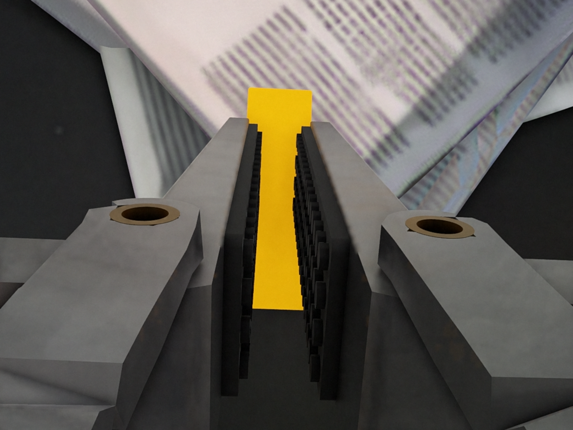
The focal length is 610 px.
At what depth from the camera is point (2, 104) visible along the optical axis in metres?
0.188

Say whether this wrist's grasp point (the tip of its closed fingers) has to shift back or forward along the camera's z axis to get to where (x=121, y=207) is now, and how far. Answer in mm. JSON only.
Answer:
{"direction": "back", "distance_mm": 80}

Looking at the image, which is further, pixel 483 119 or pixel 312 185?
pixel 483 119

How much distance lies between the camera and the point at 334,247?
65mm

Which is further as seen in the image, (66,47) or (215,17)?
(66,47)

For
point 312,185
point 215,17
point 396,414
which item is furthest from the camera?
point 215,17

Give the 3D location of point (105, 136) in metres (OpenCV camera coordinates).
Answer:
(-0.056, -0.024, 0.188)

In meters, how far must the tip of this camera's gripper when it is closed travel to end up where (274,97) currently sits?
0.019

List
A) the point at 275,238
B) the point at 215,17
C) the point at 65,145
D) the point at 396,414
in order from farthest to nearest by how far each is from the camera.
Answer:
the point at 65,145, the point at 215,17, the point at 275,238, the point at 396,414

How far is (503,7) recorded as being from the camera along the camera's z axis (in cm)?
17.2

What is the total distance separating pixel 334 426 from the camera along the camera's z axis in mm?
179

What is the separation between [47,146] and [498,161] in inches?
5.55

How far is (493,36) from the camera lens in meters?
0.172

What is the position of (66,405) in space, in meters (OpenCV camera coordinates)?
(-0.010, 0.009, 0.029)

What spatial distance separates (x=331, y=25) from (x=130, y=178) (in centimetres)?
7.5

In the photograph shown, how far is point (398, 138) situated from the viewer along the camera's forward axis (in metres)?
0.169

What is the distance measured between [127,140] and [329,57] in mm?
65

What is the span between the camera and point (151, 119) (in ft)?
0.599

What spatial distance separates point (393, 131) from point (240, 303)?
0.113m

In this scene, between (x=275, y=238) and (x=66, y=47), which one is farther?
(x=66, y=47)

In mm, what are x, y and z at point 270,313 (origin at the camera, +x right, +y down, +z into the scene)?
(-5, 30, 183)

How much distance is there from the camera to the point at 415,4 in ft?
0.560

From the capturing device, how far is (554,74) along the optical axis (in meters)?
0.182

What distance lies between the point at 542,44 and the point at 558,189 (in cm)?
4.7

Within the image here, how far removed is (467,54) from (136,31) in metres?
0.093

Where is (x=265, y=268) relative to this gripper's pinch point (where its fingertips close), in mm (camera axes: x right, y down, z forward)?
(-3, 22, 2)

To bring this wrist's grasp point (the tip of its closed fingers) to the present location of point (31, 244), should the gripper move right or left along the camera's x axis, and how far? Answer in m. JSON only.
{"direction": "left", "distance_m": 0.022}
